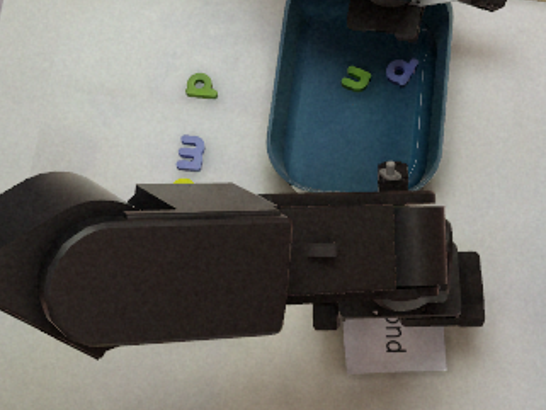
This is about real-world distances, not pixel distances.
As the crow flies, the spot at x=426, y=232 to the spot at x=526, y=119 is 0.4 meters.
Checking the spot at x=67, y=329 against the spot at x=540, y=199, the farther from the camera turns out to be the spot at x=540, y=199.
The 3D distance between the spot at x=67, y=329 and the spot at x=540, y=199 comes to 0.6 meters.
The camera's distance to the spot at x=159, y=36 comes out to 1.3 meters.
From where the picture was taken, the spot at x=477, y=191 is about 1.2 meters away.
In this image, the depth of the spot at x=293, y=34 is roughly 1.3 meters.
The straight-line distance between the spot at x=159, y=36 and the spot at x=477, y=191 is 0.4 meters.
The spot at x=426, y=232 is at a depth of 0.9 meters.
